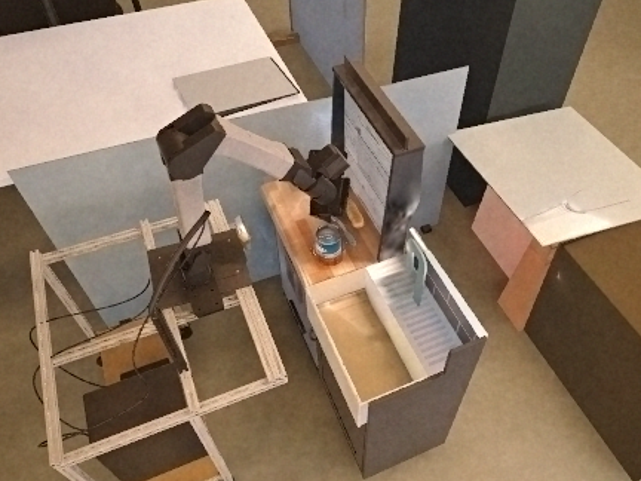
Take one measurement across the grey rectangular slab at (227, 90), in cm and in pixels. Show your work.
Physical size ≈ 30.4 cm
Opposite edges: (185, 100), (287, 77)
Size in pixels = √((287 - 185)² + (100 - 77)²) = 105 px
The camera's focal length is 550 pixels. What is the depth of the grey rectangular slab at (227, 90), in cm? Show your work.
Depth = focal length × physical size / size in pixels = 550 × 30.4 / 105 = 159.2 cm
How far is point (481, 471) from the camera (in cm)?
163.2
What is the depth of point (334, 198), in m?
1.301
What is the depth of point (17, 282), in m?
2.014
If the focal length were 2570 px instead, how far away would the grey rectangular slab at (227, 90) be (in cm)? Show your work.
Depth = focal length × physical size / size in pixels = 2570 × 30.4 / 105 = 744.1 cm
